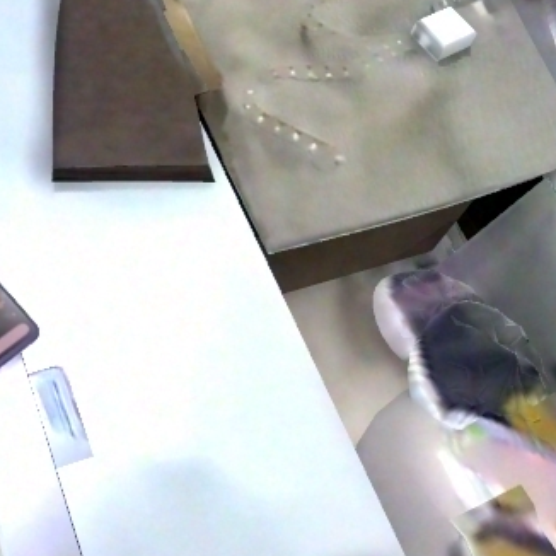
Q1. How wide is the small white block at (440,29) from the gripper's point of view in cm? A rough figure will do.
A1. approx. 6cm

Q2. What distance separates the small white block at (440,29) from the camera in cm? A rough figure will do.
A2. approx. 84cm

